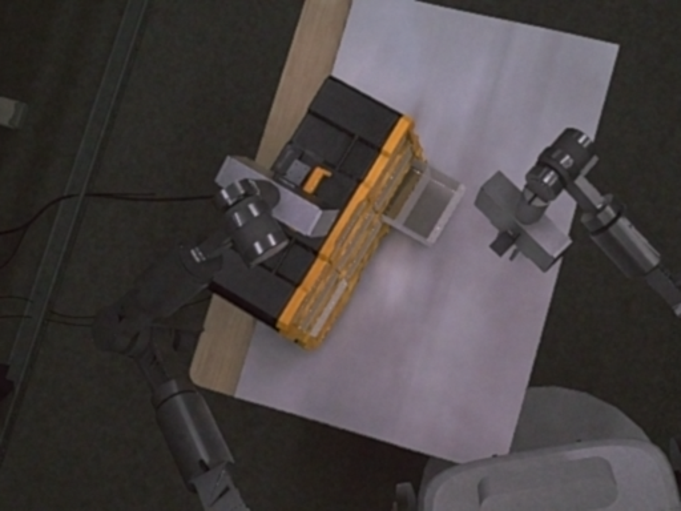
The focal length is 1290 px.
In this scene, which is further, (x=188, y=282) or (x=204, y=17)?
(x=204, y=17)

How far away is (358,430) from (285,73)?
683 mm

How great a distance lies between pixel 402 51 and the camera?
2377 millimetres

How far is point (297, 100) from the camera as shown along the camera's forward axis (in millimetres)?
2413

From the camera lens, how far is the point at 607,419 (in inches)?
101.18

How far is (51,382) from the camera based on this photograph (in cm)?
304.2

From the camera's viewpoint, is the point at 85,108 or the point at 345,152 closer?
the point at 345,152

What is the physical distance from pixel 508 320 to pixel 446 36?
1.761ft

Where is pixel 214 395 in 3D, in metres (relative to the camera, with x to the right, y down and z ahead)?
(-0.291, 0.325, 2.979)

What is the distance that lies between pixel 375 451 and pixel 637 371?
2.000ft

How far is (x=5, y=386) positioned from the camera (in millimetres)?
2962

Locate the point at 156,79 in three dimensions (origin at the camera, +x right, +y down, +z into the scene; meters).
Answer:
(-0.449, -0.430, 3.139)

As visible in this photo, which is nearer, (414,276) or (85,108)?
(414,276)

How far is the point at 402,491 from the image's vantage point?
170.0 centimetres

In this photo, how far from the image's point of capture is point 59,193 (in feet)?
10.25

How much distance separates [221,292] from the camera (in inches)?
80.05

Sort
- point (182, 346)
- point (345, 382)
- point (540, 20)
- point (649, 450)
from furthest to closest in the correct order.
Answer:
point (540, 20)
point (345, 382)
point (182, 346)
point (649, 450)

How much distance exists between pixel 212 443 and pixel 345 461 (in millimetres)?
1184

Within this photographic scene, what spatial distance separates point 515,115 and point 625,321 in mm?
750

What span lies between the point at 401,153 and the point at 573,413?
2.502 ft

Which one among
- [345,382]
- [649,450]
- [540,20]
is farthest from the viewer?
[540,20]

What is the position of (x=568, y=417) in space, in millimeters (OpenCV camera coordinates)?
(458, 324, 2582)

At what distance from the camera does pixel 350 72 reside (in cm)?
238.5
